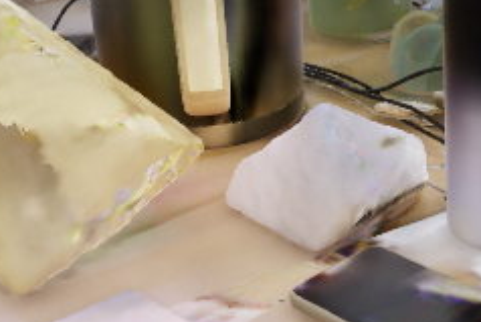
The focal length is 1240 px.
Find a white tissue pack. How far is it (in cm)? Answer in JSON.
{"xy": [314, 158], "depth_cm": 74.7}
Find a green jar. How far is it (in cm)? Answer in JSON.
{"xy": [340, 7], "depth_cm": 108.4}
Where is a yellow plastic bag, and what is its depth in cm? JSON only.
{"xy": [59, 120], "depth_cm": 67.8}
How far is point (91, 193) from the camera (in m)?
0.684
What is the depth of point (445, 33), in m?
0.696
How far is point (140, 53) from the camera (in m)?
0.865
